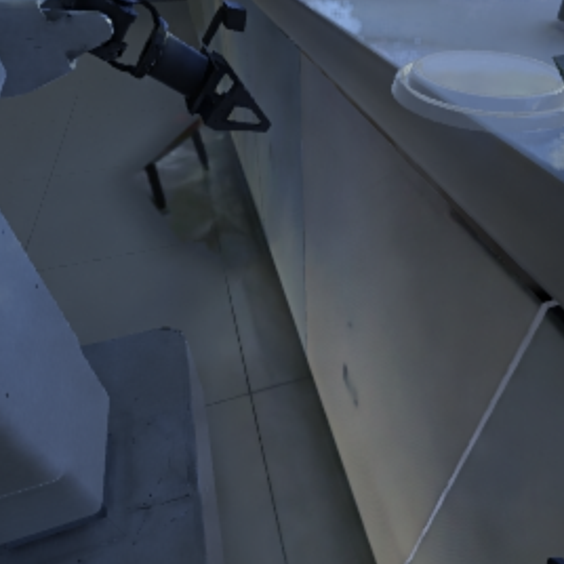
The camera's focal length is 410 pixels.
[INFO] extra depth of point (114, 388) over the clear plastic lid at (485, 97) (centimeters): 61
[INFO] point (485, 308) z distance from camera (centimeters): 22
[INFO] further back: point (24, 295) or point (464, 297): point (24, 295)
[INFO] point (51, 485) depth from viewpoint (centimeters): 49
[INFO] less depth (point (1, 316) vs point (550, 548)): point (550, 548)
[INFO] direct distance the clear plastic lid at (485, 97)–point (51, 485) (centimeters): 54
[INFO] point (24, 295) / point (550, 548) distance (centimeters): 48
